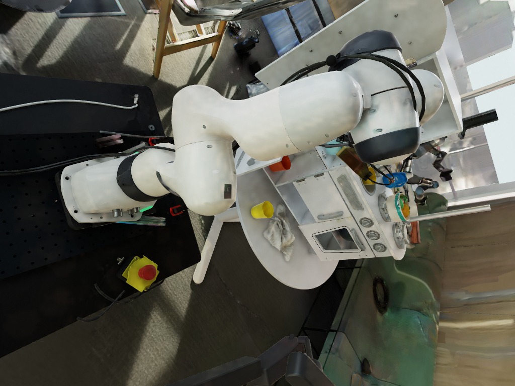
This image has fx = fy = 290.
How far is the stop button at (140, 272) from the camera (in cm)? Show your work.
Real size ≈ 9.5 cm
Opposite edges: (124, 262), (153, 281)
Size in pixels = sqrt((153 - 124)^2 + (281 - 262)^2) = 35 px
Depth = focal length * real size / size in pixels = 290 * 9.5 / 35 = 78.7 cm
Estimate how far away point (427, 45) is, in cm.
81.0
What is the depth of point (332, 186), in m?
1.241
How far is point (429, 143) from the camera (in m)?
2.221
